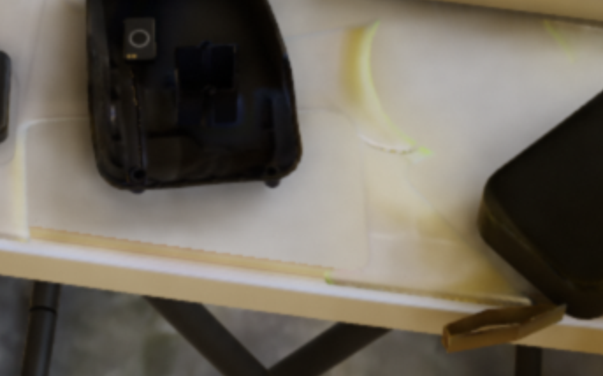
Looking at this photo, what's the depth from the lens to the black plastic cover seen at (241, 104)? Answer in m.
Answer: about 1.36 metres
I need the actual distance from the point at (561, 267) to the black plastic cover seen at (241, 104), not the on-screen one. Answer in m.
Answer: about 0.18 metres
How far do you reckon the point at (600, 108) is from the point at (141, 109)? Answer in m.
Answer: about 0.22 metres
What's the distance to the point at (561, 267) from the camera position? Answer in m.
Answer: about 1.30 metres
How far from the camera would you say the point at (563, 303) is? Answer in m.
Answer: about 1.31 metres
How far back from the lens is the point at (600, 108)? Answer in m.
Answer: about 1.34 metres
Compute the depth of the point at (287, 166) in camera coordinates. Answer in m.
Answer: about 1.33 metres
